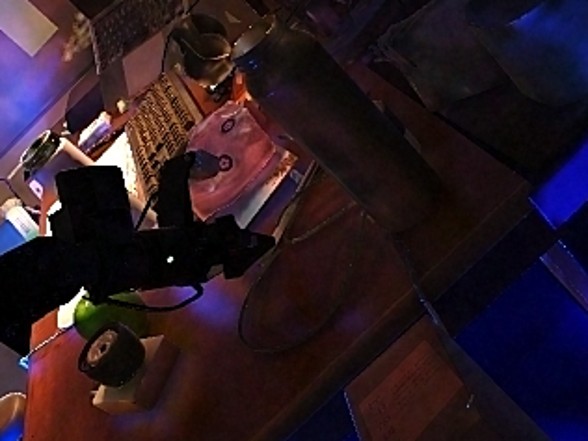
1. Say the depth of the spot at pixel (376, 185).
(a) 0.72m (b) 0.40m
(a) 0.72m
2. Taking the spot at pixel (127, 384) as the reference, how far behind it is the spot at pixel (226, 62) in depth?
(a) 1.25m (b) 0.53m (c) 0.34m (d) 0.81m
(b) 0.53m
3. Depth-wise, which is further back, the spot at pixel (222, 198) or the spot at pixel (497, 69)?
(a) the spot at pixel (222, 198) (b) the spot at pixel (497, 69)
(a) the spot at pixel (222, 198)
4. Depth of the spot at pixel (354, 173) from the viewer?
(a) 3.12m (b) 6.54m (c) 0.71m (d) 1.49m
(c) 0.71m
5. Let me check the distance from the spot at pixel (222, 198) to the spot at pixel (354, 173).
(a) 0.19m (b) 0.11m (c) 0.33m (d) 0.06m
(c) 0.33m
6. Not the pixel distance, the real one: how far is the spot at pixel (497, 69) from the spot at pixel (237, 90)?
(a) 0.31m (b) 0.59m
(b) 0.59m
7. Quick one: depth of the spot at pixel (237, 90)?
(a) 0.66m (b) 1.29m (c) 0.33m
(b) 1.29m
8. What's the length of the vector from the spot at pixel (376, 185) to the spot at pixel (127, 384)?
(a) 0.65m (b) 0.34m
(b) 0.34m
